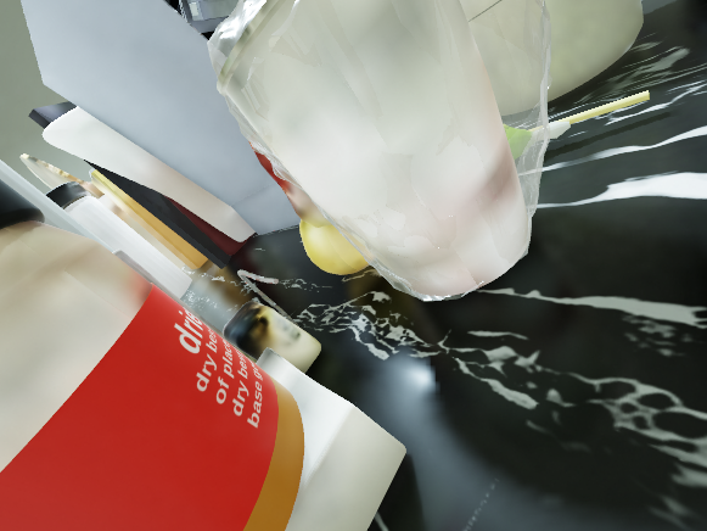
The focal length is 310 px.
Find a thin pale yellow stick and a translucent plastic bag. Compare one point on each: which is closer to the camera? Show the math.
Thin pale yellow stick: at (562, 124), depth ≈ 16.0 cm
Translucent plastic bag: at (399, 128), depth ≈ 9.7 cm
Depths: 9.7 < 16.0
Answer: translucent plastic bag
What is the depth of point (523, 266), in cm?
13.2
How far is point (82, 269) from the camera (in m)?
0.07
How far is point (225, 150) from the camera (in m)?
0.31
